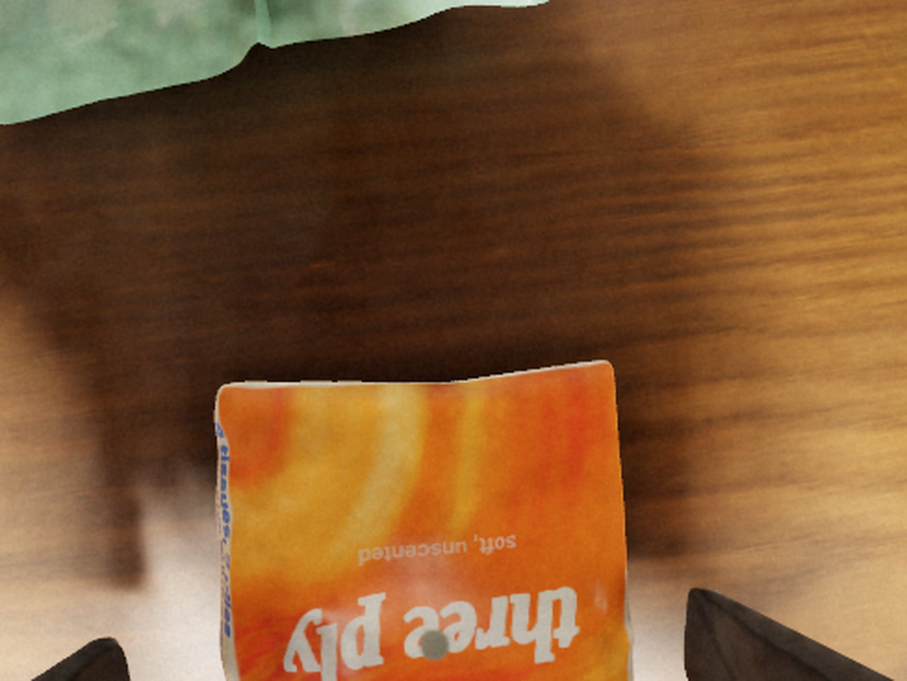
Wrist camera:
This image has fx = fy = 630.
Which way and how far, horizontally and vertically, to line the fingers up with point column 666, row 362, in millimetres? Right by 47 mm, up by 35 mm.
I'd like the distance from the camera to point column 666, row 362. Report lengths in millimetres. 110 mm.
